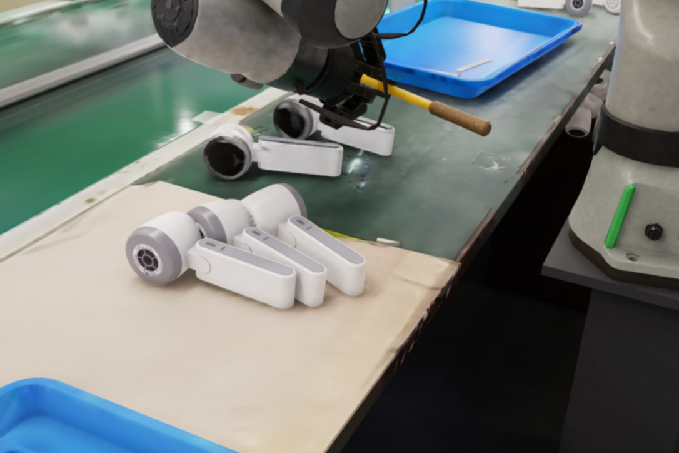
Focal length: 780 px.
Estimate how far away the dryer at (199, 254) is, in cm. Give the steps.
Actual size: about 16.7 cm
Opposite edges: (127, 240), (296, 273)
Size in pixels = sqrt((296 - 127)^2 + (273 - 240)^2) = 172 px
Depth = focal length * actual size / size in pixels = 780 * 16.7 / 172 = 75.7 cm
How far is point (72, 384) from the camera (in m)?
0.634
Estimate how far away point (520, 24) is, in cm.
161.4
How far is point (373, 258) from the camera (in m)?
0.822
